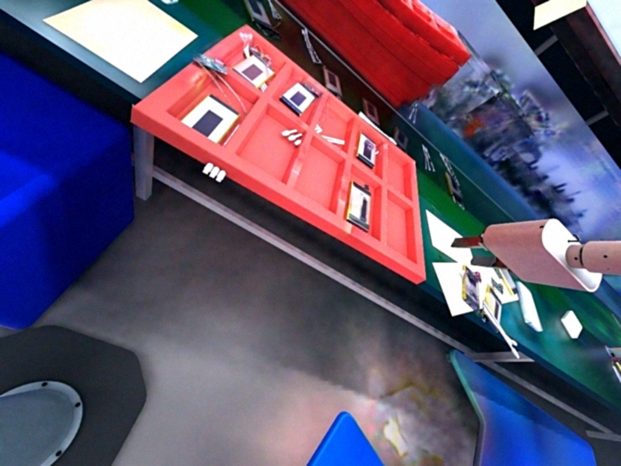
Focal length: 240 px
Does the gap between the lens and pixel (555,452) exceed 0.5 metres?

yes

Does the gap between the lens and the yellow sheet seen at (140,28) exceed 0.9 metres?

no

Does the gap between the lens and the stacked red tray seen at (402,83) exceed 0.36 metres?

yes

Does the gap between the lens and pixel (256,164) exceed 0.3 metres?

yes

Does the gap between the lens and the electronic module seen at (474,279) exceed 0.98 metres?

no

